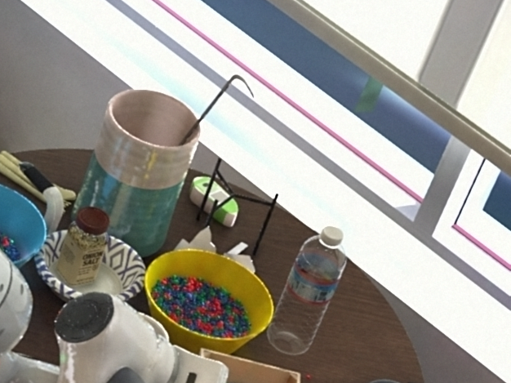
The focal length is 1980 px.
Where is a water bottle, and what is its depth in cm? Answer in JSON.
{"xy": [312, 304], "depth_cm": 258.1}
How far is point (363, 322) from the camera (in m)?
2.74
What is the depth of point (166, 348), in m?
2.18
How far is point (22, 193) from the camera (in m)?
2.77
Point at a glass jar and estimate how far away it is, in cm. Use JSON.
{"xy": [87, 255], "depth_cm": 259.8}
